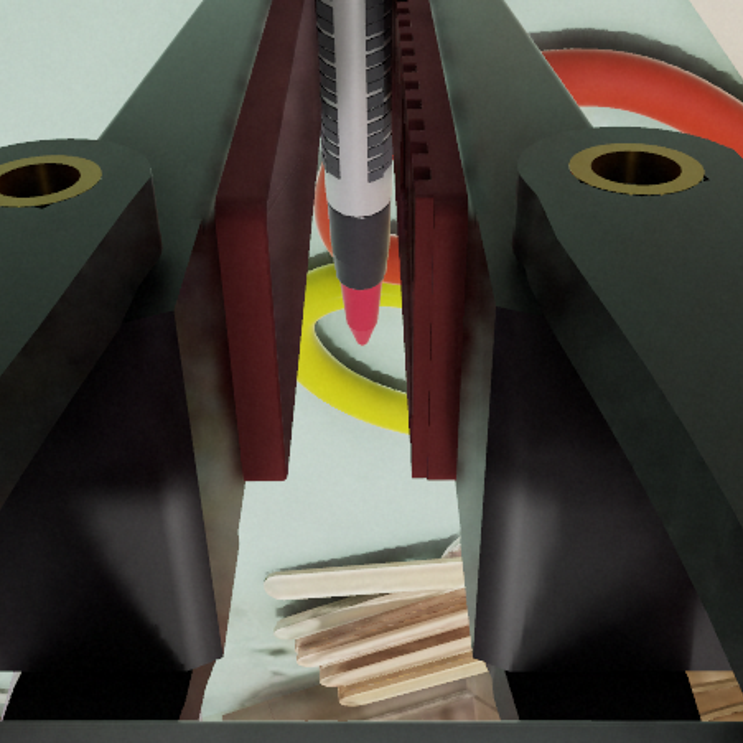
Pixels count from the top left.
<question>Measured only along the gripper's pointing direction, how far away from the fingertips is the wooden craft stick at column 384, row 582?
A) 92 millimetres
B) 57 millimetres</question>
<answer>A</answer>
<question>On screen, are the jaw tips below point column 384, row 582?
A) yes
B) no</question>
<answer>B</answer>
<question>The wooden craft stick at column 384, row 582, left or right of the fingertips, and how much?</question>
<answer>Right: 10 millimetres</answer>
